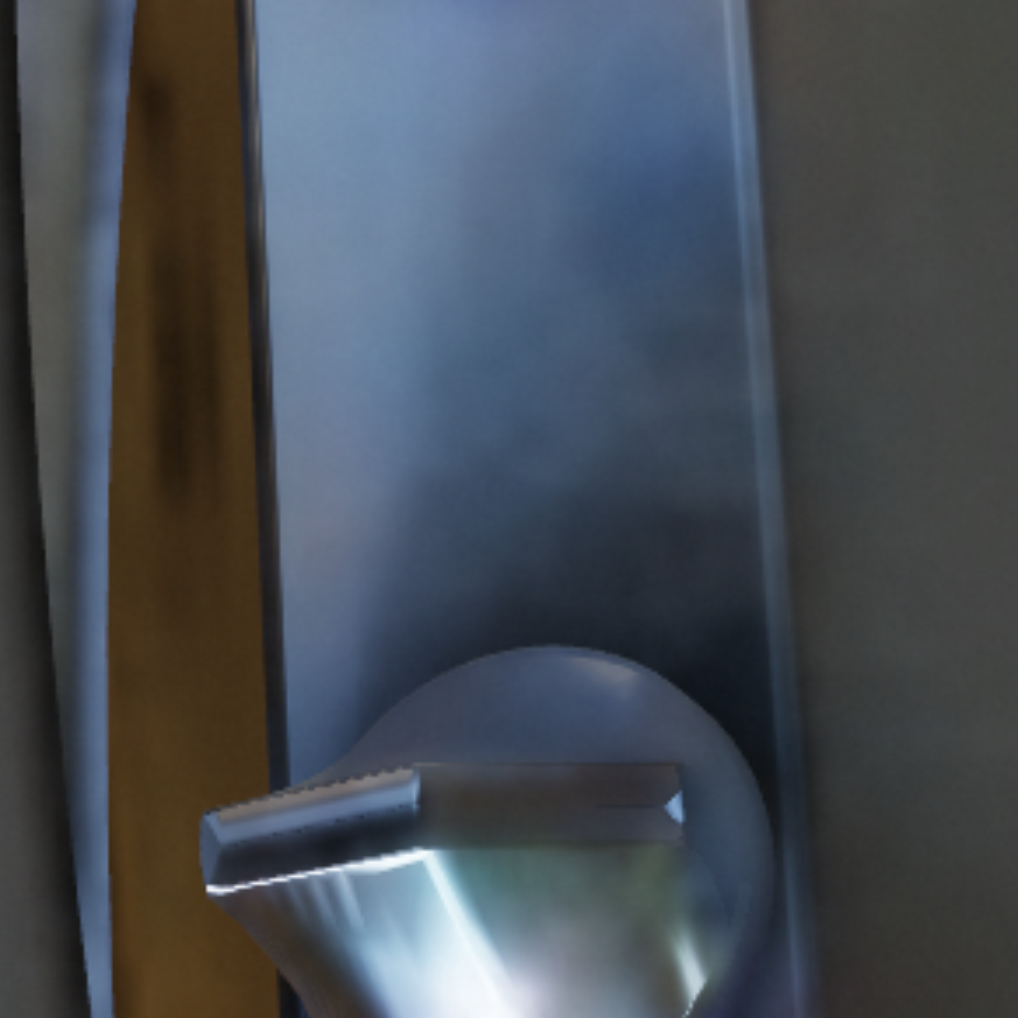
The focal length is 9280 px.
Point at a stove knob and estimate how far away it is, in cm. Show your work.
Pixel: (477, 869)
Endpoints: (200, 844), (773, 844)
Apparent size = 773 - 200 = 573 px
True size ≈ 5.3 cm
Distance = focal length · true size / apparent size = 9280 · 5.3 / 573 = 85.8 cm
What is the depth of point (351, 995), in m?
0.849
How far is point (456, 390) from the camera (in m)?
0.892
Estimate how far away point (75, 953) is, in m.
0.941
